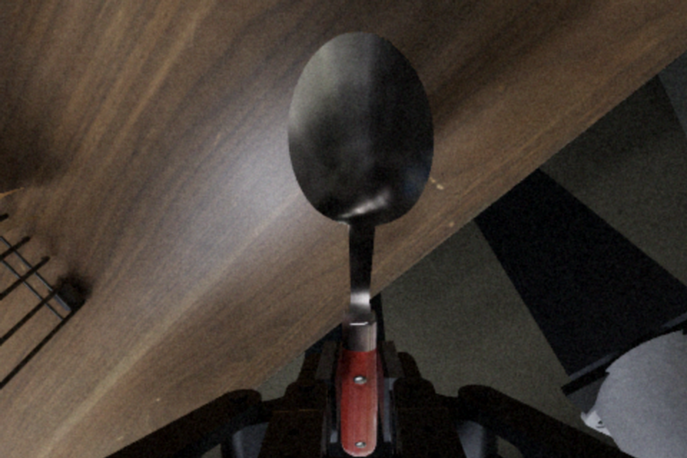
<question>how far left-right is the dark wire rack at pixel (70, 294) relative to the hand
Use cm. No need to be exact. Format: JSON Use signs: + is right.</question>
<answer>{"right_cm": -23}</answer>
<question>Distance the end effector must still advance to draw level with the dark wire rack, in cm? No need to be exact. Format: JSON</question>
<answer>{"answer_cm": 16}</answer>
